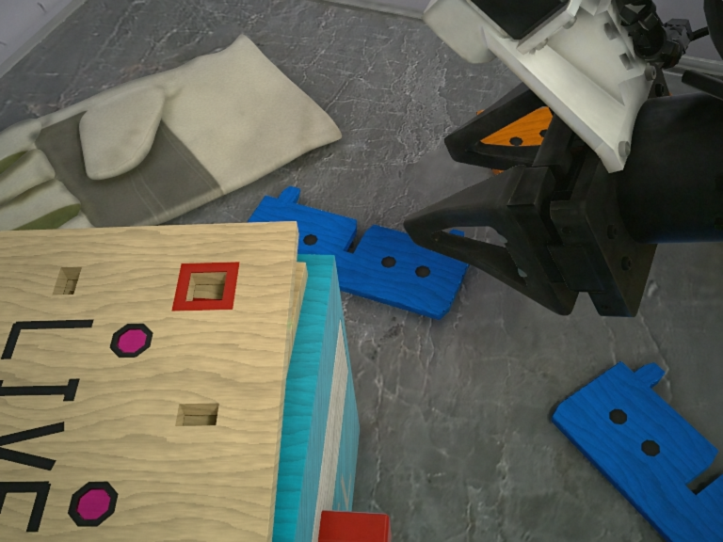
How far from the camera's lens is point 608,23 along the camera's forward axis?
28.3 cm

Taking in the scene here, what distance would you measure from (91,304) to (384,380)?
18.0 cm

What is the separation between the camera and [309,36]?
60.3 centimetres

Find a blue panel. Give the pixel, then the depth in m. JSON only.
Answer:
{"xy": [651, 449], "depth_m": 0.373}

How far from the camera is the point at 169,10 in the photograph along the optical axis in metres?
0.636

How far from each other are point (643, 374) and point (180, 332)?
24.0cm

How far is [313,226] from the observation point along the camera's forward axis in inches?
18.69

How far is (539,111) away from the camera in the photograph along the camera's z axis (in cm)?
52.4

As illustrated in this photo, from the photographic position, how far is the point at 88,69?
1.952ft

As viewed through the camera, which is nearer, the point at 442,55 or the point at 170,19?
the point at 442,55

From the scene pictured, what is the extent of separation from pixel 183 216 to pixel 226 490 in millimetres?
294

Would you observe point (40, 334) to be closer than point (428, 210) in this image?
Yes

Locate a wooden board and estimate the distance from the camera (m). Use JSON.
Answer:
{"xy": [302, 269], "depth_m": 0.282}

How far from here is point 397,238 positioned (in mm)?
464

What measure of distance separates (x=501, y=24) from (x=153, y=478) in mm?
185

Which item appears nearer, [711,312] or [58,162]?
[711,312]

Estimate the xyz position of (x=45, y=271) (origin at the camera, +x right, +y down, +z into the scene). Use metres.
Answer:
(-0.107, 0.000, 0.280)

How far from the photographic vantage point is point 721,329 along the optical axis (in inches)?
16.46

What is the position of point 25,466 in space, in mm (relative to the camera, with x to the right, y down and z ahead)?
(-95, 55, 234)
